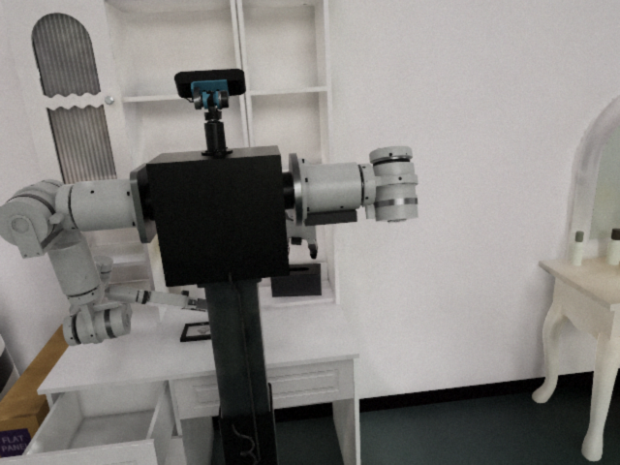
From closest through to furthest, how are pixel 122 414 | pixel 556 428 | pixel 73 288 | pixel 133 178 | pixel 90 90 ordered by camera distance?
pixel 133 178, pixel 73 288, pixel 90 90, pixel 122 414, pixel 556 428

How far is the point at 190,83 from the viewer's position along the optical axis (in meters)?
1.009

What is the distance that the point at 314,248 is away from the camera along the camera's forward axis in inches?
72.58

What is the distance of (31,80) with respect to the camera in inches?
57.63

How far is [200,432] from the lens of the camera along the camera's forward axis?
1867 mm

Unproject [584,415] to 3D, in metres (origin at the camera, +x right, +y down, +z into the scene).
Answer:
(1.337, 0.889, 2.223)

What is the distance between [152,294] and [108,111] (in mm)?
627

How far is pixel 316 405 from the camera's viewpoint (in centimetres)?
228.4

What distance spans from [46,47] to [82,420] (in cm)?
125.1

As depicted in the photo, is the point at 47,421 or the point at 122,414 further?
the point at 122,414

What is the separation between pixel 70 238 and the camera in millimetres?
1125

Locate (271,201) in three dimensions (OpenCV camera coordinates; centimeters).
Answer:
(-8.4, -6.7, 100.5)

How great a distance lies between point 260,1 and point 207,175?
916mm

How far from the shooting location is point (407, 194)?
1.066 metres

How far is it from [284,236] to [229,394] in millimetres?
451

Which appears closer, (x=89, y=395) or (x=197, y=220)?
(x=197, y=220)

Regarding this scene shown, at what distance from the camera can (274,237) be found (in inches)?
40.56
